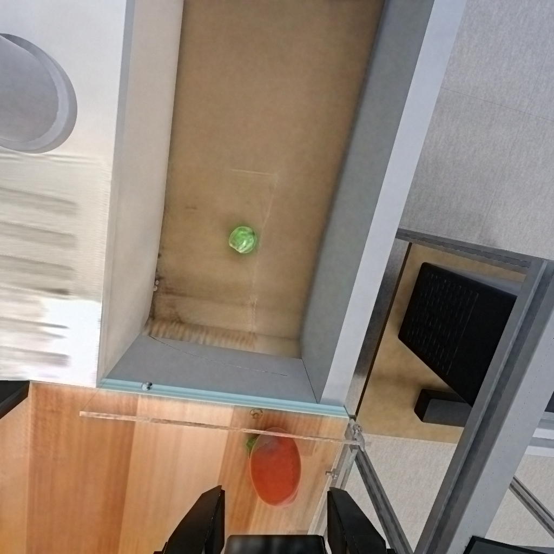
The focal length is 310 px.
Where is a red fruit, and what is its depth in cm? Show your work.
Position in the image: (282, 480)
Edge pixels: (250, 473), (301, 466)
Size in pixels = sqrt((301 - 250)^2 + (473 - 466)^2) = 51 px
Physical size ≈ 3.1 cm
Distance from the camera = focal length * physical size / size in pixels = 310 * 3.1 / 51 = 18.8 cm
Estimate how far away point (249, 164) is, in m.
0.27
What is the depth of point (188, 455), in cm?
21.0
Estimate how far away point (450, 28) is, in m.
0.17
